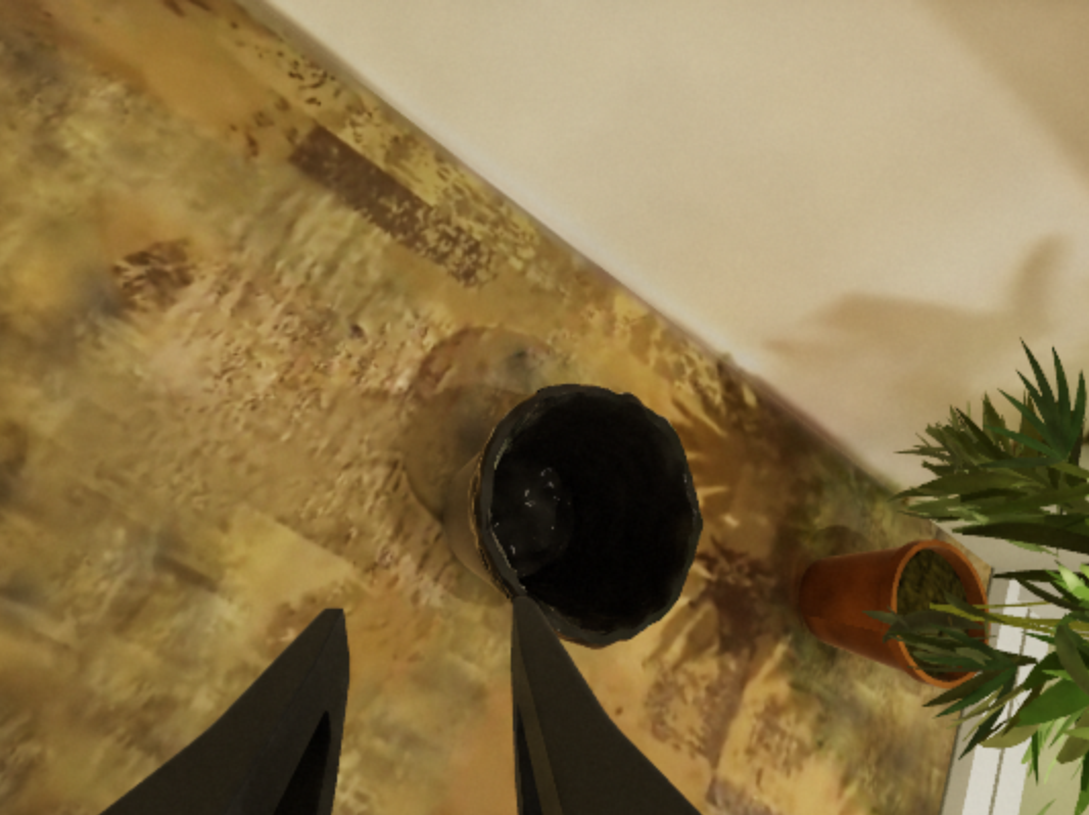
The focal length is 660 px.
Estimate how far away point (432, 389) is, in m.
0.94
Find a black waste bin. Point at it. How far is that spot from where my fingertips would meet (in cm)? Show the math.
Where the fingertips would meet: pixel (428, 633), depth ≈ 10.6 cm
Black waste bin: pixel (595, 540), depth ≈ 87.4 cm
Ahead = object depth − fingertip depth = 87.4 − 10.6 = 76.8 cm
Right of the fingertips ≈ 16.5 cm
Down from the fingertips ≈ 13.7 cm
Total distance = √(ahead² + right² + down²) = √(76.8² + 16.5² + 13.7²) = 79.7 cm
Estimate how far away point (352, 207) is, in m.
0.94
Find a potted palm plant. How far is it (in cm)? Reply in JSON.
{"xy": [914, 591], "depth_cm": 97.0}
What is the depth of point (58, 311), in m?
0.78
